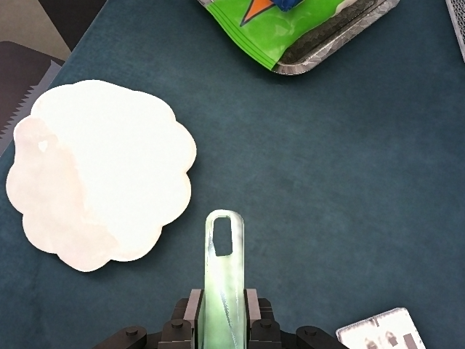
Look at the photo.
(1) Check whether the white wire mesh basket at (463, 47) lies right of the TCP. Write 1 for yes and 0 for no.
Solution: 1
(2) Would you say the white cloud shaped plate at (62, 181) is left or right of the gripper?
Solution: left
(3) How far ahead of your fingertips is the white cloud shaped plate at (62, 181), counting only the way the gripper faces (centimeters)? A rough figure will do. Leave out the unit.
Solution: 13
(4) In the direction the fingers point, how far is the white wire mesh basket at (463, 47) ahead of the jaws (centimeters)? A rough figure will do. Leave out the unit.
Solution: 21
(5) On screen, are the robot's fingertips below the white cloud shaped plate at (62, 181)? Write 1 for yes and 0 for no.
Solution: 1
